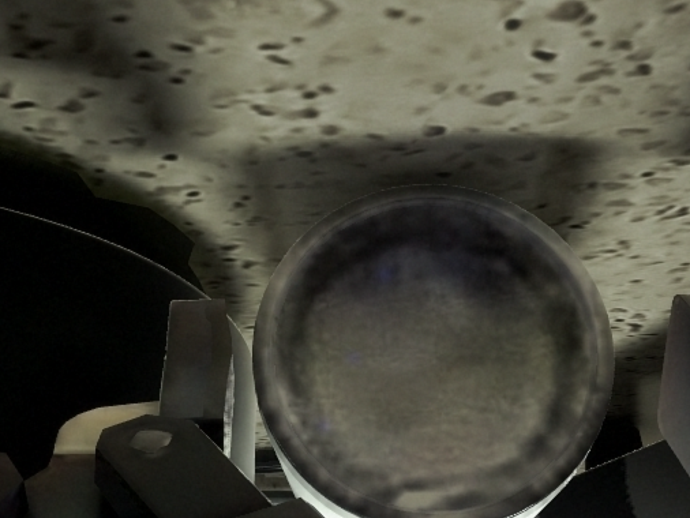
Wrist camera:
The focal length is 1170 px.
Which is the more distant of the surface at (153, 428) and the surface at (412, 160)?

the surface at (412, 160)

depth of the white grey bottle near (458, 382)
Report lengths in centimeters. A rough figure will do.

18 cm

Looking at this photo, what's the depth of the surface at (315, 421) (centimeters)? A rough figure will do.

17 cm

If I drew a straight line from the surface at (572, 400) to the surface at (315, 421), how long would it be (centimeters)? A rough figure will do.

4 cm

